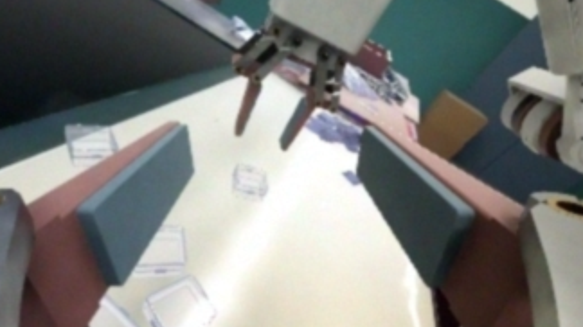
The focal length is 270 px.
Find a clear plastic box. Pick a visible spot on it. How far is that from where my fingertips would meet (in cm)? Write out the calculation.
Where the fingertips would meet: at (275, 143), depth ≈ 11.0 cm
Clear plastic box: at (252, 176), depth ≈ 31.6 cm
Ahead = object depth - fingertip depth = 31.6 - 11.0 = 20.6 cm
Right of the fingertips ≈ -2.6 cm
Down from the fingertips ≈ -0.3 cm
Distance = √(ahead² + right² + down²) = √(20.6² + (-2.6)² + (-0.3)²) = 20.8 cm
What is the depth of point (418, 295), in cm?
32.9
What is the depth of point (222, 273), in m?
0.239
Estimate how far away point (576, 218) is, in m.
0.035
